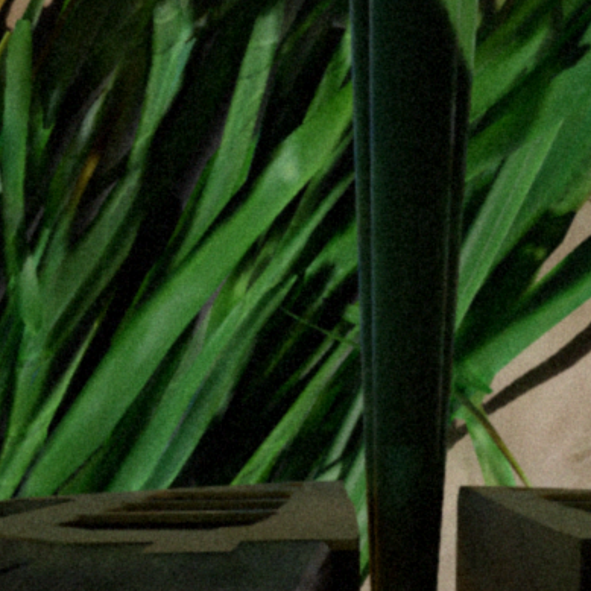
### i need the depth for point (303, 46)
Roughly 24.0 centimetres

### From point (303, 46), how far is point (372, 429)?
Roughly 16.0 centimetres

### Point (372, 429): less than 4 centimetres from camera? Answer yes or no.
No

